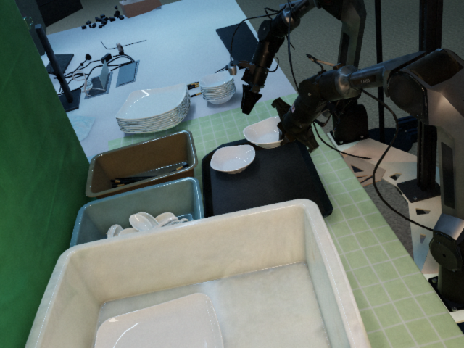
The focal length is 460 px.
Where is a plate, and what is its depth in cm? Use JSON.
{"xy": [156, 98], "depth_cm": 170.1}
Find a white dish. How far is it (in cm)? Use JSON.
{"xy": [268, 129], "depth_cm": 118.8}
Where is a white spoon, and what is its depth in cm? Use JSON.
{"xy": [135, 219], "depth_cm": 114.3}
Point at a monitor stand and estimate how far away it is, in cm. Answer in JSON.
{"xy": [69, 104], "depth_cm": 197.5}
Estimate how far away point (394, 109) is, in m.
2.864
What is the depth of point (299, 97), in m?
0.928
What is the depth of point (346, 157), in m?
1.239
